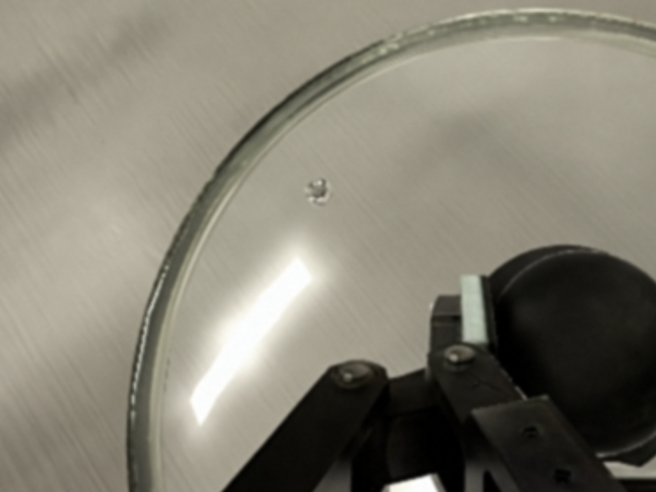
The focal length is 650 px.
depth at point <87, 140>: 43.1 cm
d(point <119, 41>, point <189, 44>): 4.7 cm
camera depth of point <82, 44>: 45.6 cm
